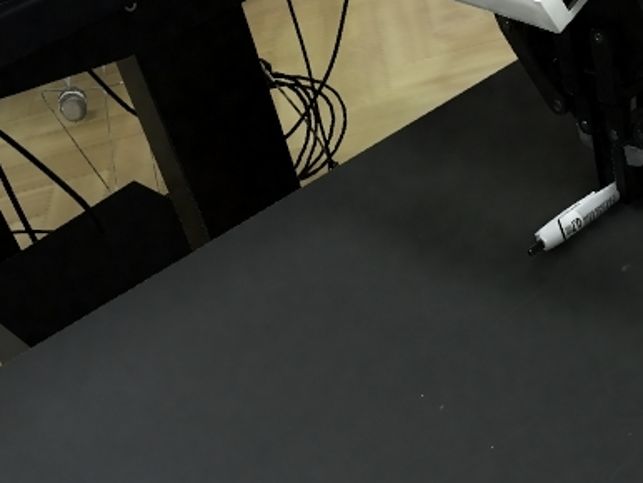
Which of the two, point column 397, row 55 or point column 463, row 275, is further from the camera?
point column 397, row 55
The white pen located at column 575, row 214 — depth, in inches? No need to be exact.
23
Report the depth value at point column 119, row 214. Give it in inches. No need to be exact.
50
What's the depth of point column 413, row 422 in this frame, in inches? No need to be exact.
20
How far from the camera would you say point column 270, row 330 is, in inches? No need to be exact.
23
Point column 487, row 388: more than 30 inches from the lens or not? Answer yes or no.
No
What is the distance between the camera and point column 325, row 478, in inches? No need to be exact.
19
